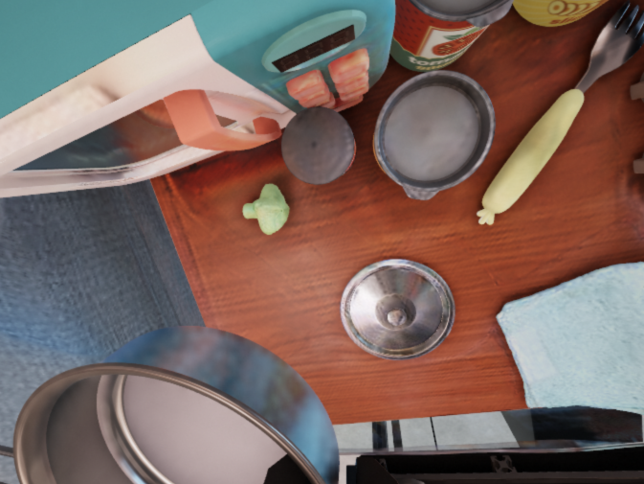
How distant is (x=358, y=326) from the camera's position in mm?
272

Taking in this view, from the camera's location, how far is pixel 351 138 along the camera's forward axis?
0.568 ft

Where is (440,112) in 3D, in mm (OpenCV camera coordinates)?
(70, -76, 174)

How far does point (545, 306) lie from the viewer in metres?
0.235

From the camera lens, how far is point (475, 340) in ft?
0.858

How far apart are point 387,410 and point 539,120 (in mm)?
282

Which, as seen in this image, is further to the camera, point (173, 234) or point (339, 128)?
point (173, 234)

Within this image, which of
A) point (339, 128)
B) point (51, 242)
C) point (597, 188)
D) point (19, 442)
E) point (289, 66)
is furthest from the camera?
point (51, 242)

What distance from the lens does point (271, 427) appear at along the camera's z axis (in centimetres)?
6.2

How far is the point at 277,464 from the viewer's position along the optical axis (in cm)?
7.8

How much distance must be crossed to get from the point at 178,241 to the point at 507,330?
304 millimetres

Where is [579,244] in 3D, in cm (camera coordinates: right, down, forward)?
(19.7, 0.2, 22.9)

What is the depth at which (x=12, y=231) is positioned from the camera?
228mm

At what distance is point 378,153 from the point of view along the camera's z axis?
7.02 inches

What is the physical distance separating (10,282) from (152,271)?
121 mm

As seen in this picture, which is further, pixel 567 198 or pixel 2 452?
pixel 567 198

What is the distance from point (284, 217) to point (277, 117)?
0.249 ft
